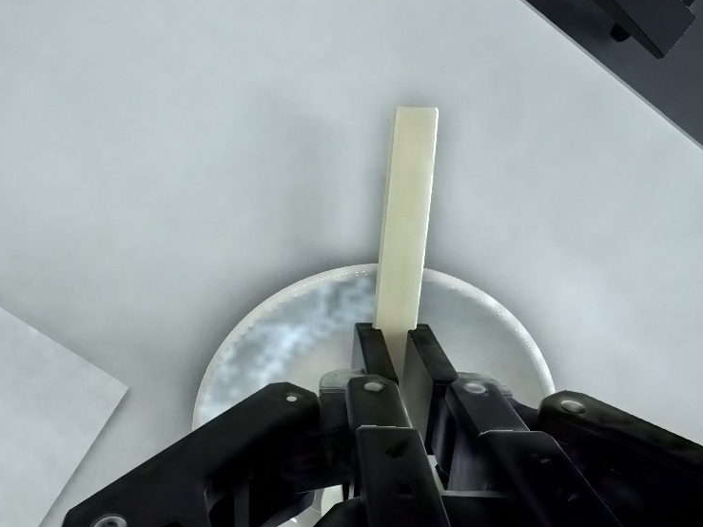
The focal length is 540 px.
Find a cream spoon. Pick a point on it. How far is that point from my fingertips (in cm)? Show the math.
Where the fingertips would meet: pixel (388, 353), depth ≈ 16.7 cm
Cream spoon: pixel (417, 132), depth ≈ 14.2 cm
Forward = object depth - fingertip depth = 14.2 - 16.7 = -2.5 cm
Right of the fingertips ≈ 0.3 cm
Down from the fingertips ≈ -5.9 cm
Straight-line distance = sqrt(forward^2 + right^2 + down^2) = sqrt((-2.5)^2 + 0.3^2 + (-5.9)^2) = 6.4 cm
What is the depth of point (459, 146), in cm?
16.9
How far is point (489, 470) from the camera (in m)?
0.098
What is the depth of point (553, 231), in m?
0.176
